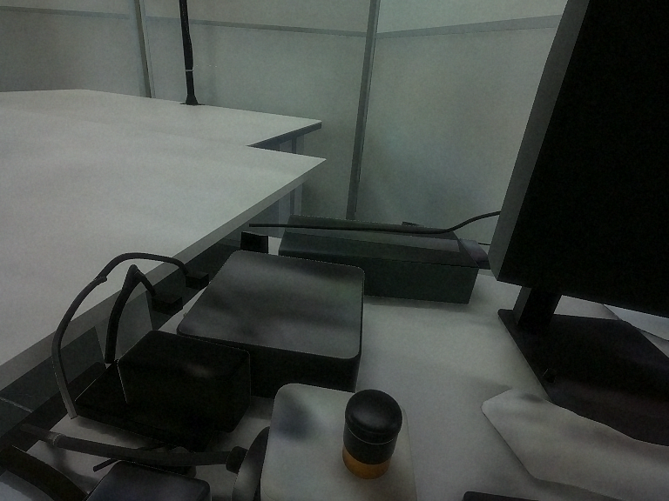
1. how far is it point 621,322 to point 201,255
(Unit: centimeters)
183.7
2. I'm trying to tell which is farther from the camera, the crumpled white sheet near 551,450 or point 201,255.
point 201,255
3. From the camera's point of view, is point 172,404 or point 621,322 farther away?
point 621,322
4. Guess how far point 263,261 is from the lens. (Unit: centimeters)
38.4
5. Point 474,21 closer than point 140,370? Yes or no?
no
